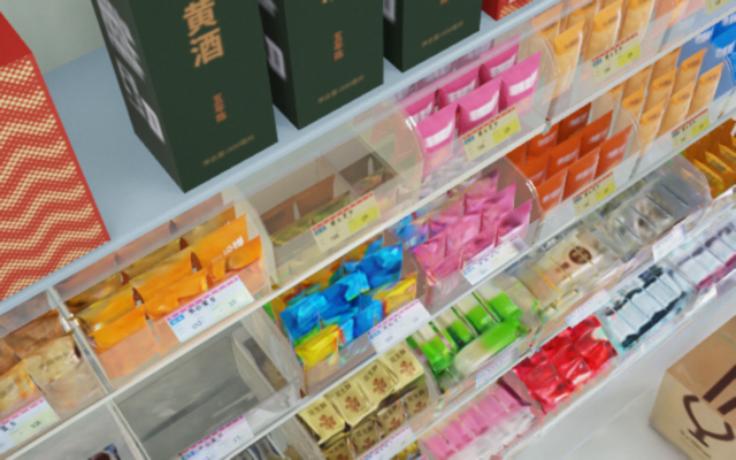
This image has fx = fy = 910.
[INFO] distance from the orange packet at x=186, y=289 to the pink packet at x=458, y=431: 0.96 m
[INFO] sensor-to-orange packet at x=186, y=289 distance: 1.08 m
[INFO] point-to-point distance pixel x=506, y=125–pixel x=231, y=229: 0.42 m
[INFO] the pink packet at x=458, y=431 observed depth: 1.89 m
